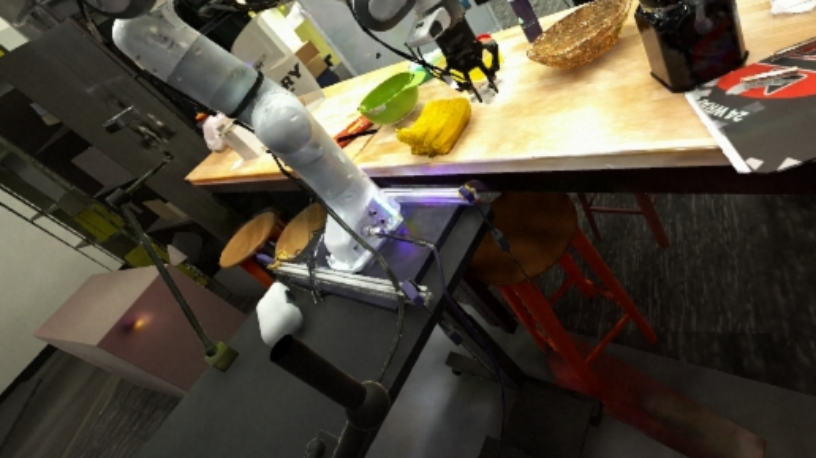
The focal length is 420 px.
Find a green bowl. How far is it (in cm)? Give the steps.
Pixel: (396, 105)
Edge pixels: (371, 121), (422, 71)
Size in the image = sqrt((422 - 371)^2 + (121 - 71)^2) = 71 px
Real size ≈ 20.2 cm
Depth = focal length * real size / size in the image = 420 * 20.2 / 71 = 119.5 cm
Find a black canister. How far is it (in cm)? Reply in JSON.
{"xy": [690, 18], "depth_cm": 60.8}
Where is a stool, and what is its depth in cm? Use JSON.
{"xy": [538, 251], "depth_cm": 104.8}
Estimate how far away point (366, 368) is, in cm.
76.9
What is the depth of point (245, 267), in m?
1.972
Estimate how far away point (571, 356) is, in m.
1.217
